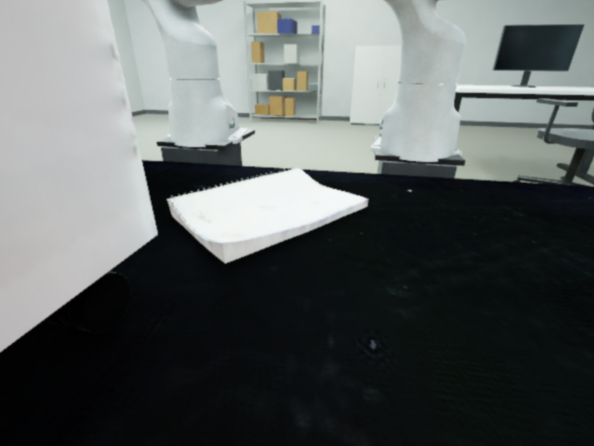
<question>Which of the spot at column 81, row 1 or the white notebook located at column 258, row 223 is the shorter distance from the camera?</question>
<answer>spot at column 81, row 1</answer>
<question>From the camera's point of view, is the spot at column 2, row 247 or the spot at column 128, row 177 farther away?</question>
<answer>spot at column 128, row 177</answer>
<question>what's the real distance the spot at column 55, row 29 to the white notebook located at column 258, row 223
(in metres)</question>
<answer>0.233</answer>
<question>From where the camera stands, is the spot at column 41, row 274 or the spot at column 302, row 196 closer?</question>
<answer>spot at column 41, row 274</answer>
